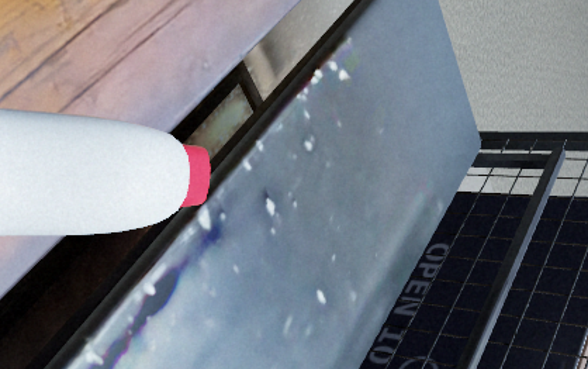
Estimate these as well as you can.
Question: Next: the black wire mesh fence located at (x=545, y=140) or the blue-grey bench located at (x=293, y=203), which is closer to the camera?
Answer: The blue-grey bench is nearer the lens.

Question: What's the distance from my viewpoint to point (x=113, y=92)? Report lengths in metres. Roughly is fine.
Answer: 0.48 m, roughly.

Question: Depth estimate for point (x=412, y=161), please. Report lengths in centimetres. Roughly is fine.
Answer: Its depth is about 126 cm.

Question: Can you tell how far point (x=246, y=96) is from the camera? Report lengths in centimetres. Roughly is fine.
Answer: Estimated at 167 cm.

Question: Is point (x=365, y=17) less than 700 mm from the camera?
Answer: no

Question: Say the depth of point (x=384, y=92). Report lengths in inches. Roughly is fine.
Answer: That's 47 in.

